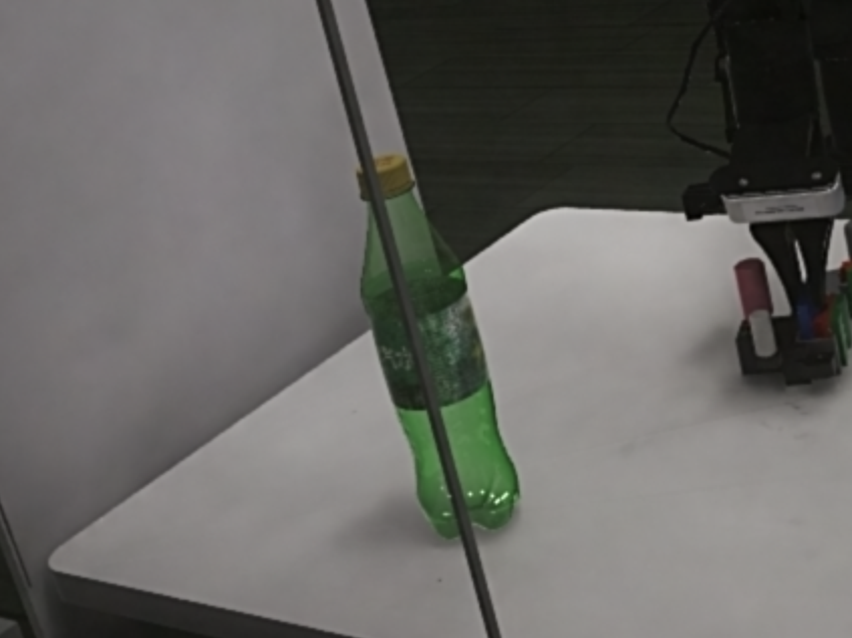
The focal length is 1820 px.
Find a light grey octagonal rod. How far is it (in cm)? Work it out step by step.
Location: (770, 351)
Edge pixels: (737, 345), (839, 352)
Span in the image = √((839 − 737)² + (352 − 345)²) = 102 px
Real span ≈ 7.3 cm
Depth = focal length × real span / span in the image = 1820 × 7.3 / 102 = 130.3 cm
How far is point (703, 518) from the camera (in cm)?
109.6
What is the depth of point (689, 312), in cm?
138.0
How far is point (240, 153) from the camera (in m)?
1.398
